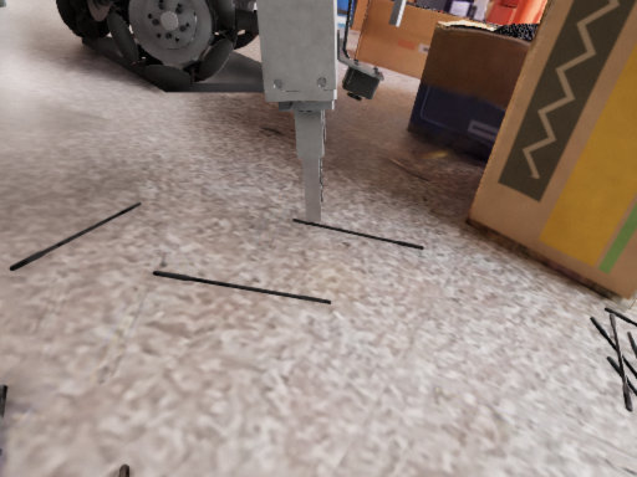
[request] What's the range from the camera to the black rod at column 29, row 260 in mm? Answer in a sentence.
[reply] I'd say 289 mm.
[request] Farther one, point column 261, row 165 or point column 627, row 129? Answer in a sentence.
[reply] Point column 261, row 165 is further away.
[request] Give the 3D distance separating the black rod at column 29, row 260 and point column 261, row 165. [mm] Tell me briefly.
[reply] Looks like 267 mm.
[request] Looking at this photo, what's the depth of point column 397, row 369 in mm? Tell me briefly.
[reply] Depth: 277 mm.
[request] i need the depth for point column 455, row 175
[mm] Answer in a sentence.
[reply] I'd estimate 625 mm.
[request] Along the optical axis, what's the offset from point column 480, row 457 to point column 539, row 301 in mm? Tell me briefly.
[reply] By about 148 mm.
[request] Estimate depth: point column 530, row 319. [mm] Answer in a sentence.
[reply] It's roughly 354 mm from the lens.
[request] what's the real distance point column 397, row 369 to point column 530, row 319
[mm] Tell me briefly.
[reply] Best guess: 138 mm.
